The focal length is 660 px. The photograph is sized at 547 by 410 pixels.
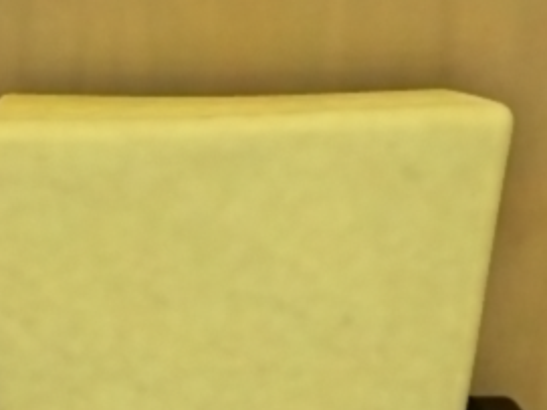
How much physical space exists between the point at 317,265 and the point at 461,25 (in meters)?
0.04

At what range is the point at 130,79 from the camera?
97 millimetres

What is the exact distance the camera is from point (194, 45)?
0.10 m

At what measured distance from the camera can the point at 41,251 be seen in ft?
0.26

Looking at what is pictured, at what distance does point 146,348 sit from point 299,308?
2.1 cm

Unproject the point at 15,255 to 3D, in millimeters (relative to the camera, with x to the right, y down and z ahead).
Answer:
(-32, 6, 79)

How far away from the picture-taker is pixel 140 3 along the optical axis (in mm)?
94

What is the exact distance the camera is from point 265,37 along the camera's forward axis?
98 mm

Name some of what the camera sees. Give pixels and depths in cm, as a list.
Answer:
- yellow sponge (231,370): 8.7 cm

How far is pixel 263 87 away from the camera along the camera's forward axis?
0.329ft

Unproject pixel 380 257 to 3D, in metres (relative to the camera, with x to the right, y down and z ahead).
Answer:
(0.013, 0.007, 0.084)

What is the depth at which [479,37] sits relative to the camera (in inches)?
4.01

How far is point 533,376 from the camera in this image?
12.1 centimetres
